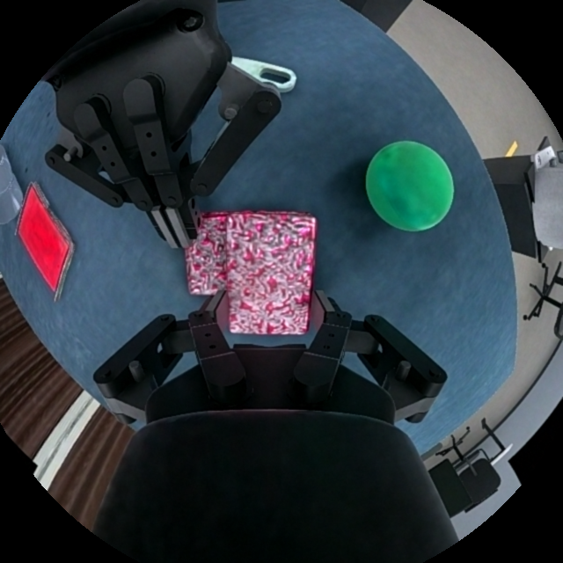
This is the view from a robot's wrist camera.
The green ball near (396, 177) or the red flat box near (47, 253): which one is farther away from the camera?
the red flat box
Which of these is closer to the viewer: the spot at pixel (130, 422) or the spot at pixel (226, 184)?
the spot at pixel (130, 422)
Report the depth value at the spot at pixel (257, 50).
10.7 cm
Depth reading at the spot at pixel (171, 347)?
10.2 cm
